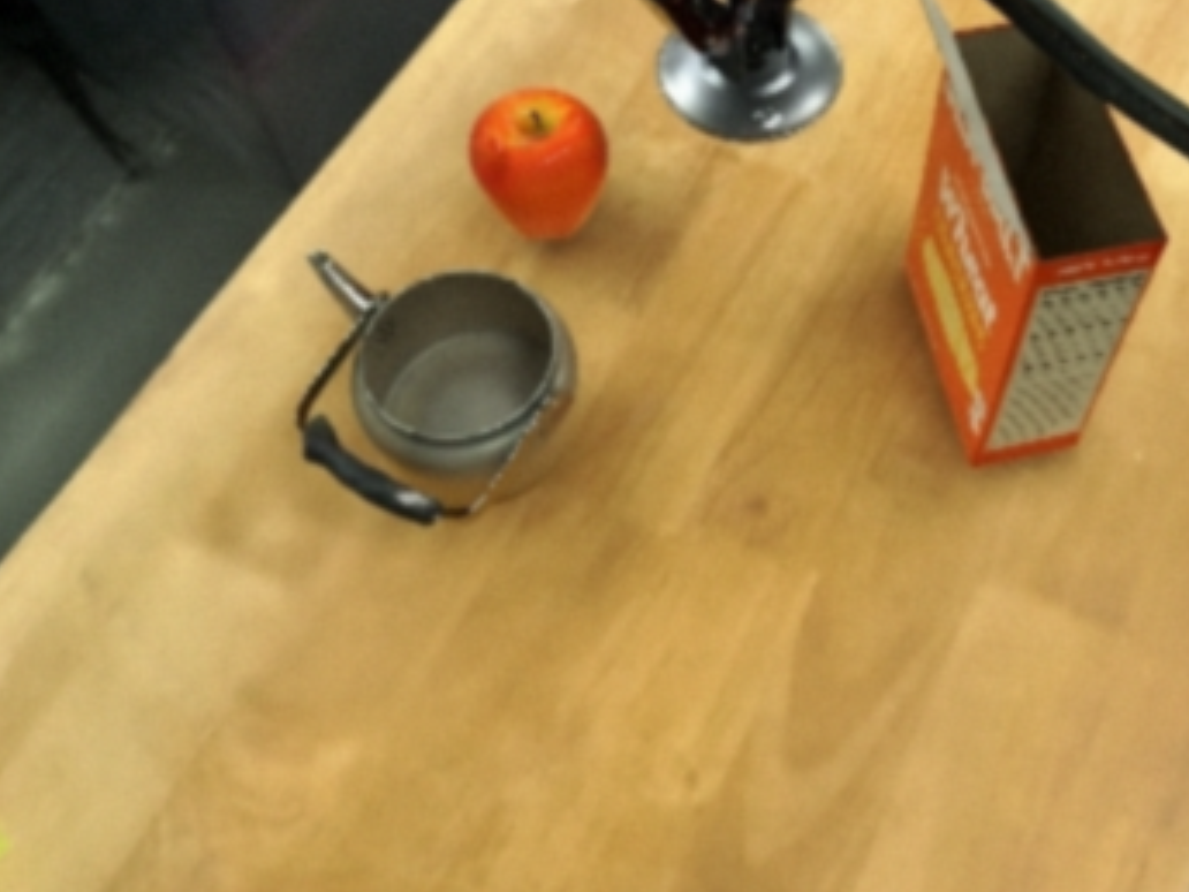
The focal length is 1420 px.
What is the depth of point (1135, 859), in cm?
65.8
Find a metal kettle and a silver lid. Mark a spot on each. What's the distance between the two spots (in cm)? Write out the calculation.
Metal kettle: pixel (464, 382), depth ≈ 77.6 cm
Silver lid: pixel (755, 115), depth ≈ 70.6 cm
Offset in the image plane ≈ 21.2 cm
Depth offset = 77.6 − 70.6 = 7.0 cm
Distance = √(offset in the image plane² + depth offset²) = √(21.2² + 7.0²) = 22.3 cm
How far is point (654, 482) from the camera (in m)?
0.750
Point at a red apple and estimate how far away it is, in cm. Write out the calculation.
Location: (565, 153)
Opposite edges: (487, 104), (590, 206)
Span in the image = √((590 − 487)² + (206 − 104)²) = 145 px
Physical span ≈ 7.9 cm
Distance = focal length × physical span / span in the image = 1420 × 7.9 / 145 = 77.4 cm
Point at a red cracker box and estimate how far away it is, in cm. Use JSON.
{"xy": [1017, 174], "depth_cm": 77.7}
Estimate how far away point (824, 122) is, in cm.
88.7
